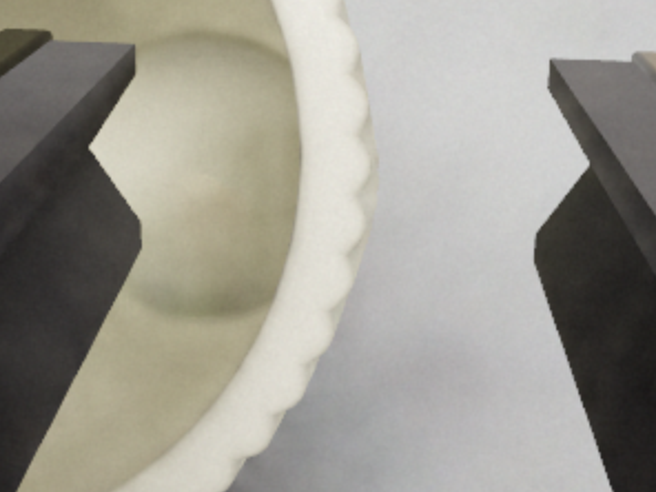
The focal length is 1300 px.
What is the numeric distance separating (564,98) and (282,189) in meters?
0.20

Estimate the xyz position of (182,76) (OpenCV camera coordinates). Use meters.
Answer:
(-0.033, -0.038, 0.300)

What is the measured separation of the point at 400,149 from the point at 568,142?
40mm

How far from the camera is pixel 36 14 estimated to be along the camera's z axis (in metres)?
0.22

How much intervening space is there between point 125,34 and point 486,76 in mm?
84

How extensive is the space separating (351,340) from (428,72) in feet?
0.21

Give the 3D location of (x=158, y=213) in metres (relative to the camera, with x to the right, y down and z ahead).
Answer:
(-0.039, -0.007, 0.302)

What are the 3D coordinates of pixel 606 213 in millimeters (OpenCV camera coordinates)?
(23, -3, 107)

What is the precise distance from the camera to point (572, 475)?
0.31 meters

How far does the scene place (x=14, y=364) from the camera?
8.5cm

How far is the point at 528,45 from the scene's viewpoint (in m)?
0.30

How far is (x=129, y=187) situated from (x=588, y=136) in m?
0.22

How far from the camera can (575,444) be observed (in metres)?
0.31

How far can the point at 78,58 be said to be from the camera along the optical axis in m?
0.11

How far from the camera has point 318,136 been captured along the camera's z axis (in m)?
0.10

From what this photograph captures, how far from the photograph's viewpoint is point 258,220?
301mm

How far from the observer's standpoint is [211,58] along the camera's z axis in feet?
0.98
